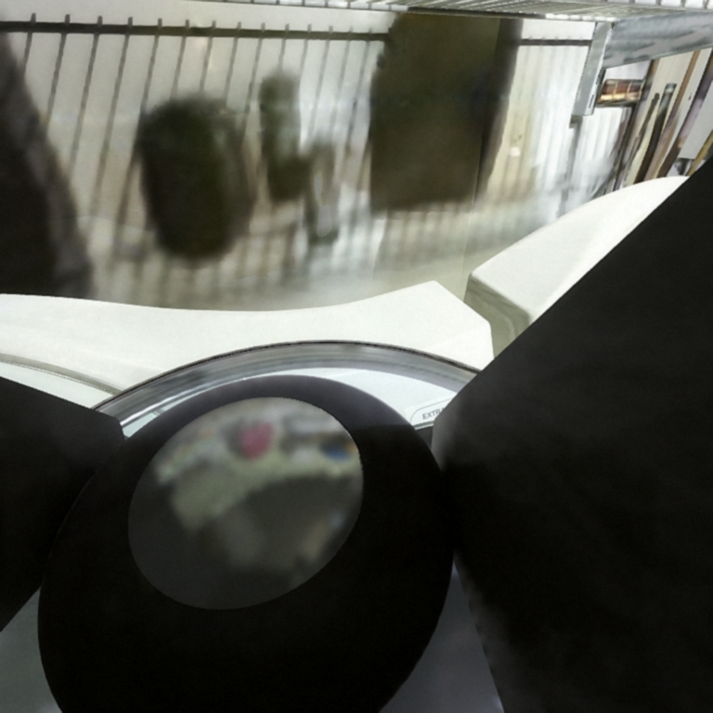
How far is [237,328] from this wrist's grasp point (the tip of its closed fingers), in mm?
260

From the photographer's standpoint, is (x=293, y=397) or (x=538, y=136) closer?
(x=293, y=397)

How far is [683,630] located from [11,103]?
0.55 metres

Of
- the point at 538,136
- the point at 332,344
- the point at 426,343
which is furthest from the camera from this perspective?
the point at 538,136

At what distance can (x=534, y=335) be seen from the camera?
0.105 feet

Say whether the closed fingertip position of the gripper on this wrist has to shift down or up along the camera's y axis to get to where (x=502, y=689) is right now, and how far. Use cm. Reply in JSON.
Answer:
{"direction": "down", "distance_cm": 1.7}

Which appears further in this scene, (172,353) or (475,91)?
(475,91)

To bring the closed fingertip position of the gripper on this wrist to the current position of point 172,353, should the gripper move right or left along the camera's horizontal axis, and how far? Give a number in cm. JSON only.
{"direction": "left", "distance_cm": 10.6}

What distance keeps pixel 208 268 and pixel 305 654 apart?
1.818ft

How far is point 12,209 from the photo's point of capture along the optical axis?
41.8 centimetres

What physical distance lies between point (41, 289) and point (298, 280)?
1.022 ft

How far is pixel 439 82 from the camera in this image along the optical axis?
55.2 cm

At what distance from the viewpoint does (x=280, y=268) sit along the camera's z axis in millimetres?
587

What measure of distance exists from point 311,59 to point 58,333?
0.42 m

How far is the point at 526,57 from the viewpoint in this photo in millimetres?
594

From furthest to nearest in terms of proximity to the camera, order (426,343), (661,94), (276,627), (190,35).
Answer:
(661,94) > (190,35) > (426,343) > (276,627)

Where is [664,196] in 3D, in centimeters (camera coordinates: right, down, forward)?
(29.2, -15.2, 38.6)

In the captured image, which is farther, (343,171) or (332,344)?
(343,171)

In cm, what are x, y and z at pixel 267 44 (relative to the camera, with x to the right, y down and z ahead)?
(-9.6, -34.0, 44.3)

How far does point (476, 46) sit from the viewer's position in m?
0.55

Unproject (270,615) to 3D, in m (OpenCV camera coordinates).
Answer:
(-0.009, 0.027, 0.042)

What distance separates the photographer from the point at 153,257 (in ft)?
1.65

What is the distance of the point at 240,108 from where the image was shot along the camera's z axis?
1.521 ft

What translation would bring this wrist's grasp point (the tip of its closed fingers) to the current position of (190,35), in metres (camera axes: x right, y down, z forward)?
(-0.152, -0.339, 0.340)

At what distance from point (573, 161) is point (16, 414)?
90.1 cm

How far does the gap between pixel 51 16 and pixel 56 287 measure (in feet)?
0.85

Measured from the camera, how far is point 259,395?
0.07 metres
